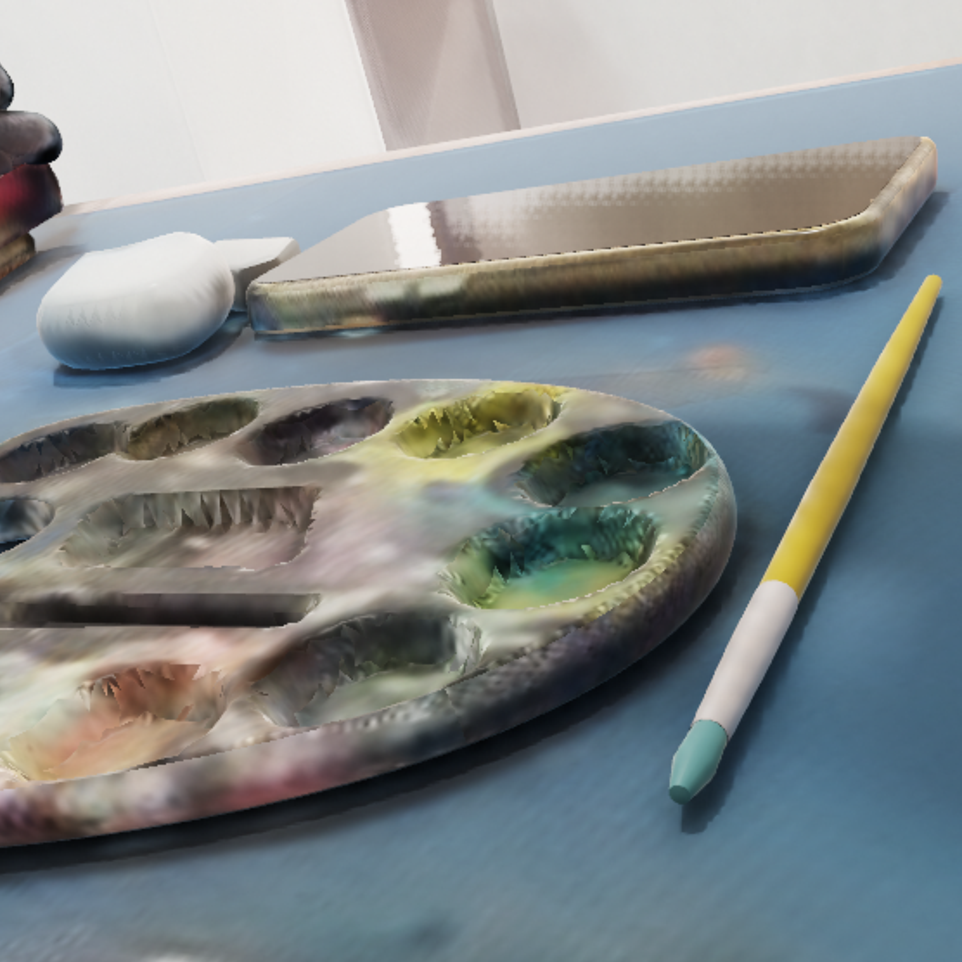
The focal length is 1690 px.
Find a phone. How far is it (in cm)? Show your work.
Pixel: (583, 229)
Endpoints: (245, 298), (921, 204)
Apparent span = √((921 - 245)² + (298 - 204)²) = 683 px
Actual span ≈ 15.6 cm
Distance from the camera = focal length · actual span / apparent span = 1690 · 15.6 / 683 = 38.6 cm
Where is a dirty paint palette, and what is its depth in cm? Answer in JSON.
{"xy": [83, 708], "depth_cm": 22.2}
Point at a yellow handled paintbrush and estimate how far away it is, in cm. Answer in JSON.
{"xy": [834, 493], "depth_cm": 23.0}
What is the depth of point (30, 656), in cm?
23.7
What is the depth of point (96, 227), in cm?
64.1
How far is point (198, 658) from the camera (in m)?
0.222
